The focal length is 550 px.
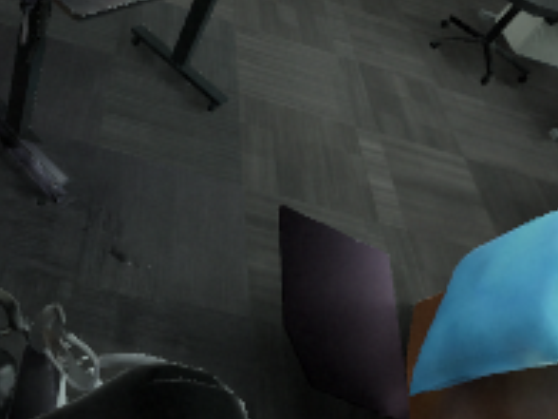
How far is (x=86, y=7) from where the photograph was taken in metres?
1.249

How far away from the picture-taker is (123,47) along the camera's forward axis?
2496 millimetres

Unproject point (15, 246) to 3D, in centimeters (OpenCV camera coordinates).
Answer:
(-84.8, 11.5, 158.2)

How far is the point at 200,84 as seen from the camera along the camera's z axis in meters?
2.445

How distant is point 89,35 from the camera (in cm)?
243.4

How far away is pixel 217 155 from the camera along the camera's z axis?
231.8cm

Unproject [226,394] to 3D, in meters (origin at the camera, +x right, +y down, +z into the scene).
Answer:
(-0.067, 0.194, 0.585)

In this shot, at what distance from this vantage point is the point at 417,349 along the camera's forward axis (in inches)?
80.99

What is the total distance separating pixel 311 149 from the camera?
2.639 meters

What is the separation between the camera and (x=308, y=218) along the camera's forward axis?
7.593ft

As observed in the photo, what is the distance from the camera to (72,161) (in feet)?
6.285
